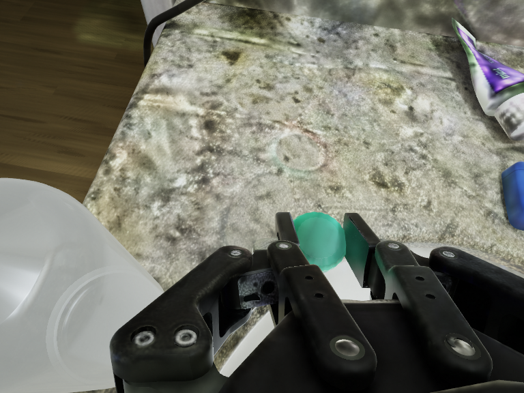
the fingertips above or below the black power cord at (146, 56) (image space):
below
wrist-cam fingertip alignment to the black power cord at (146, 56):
0.145 metres left, then 0.100 metres up
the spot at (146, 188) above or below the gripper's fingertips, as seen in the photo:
above
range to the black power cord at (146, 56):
0.363 metres
